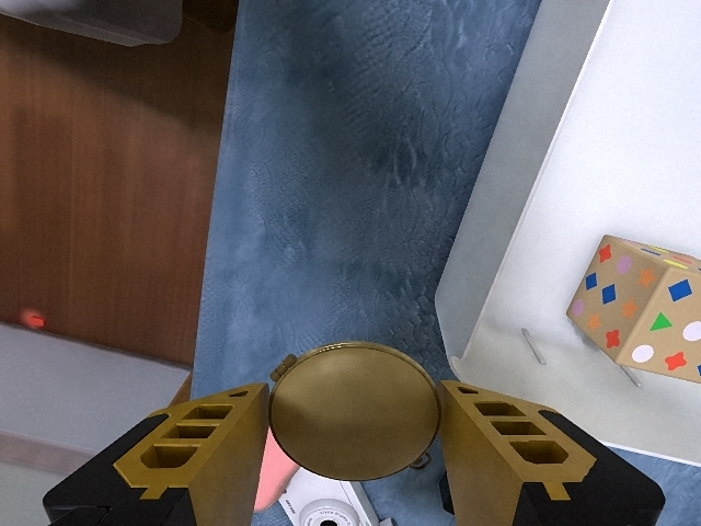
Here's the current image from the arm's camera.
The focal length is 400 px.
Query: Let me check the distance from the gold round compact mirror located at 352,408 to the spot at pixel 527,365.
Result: about 144 millimeters
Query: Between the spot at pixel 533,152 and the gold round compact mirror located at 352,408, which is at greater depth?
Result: the spot at pixel 533,152
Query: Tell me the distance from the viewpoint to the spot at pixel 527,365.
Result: about 224 millimeters
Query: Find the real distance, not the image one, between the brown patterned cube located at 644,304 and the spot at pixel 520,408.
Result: about 130 millimeters
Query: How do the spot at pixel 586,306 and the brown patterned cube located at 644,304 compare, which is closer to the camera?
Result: the brown patterned cube located at 644,304
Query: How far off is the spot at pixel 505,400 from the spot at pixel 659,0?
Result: about 215 millimeters
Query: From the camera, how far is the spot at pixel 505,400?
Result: about 116 millimeters
